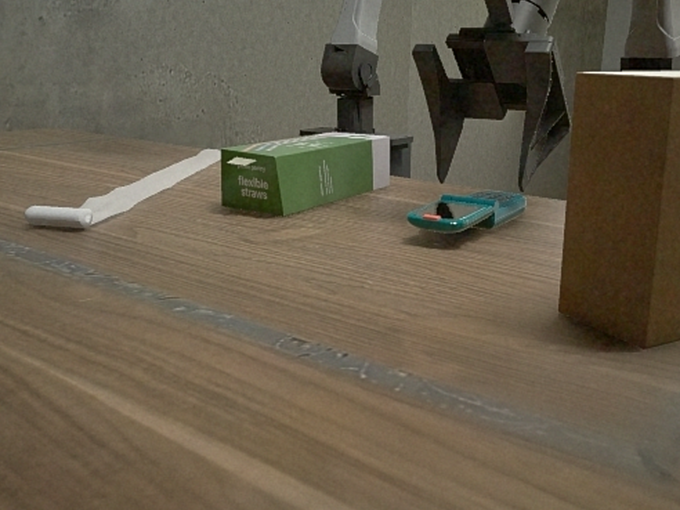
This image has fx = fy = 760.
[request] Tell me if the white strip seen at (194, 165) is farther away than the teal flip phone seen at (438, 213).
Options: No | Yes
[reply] Yes
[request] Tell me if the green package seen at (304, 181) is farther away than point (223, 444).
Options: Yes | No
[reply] Yes
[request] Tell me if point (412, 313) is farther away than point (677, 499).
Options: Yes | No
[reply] Yes
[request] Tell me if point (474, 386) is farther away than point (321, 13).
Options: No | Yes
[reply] No
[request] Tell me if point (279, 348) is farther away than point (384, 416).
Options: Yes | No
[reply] Yes
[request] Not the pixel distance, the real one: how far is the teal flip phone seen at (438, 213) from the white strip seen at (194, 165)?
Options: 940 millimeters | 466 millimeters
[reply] 466 millimeters
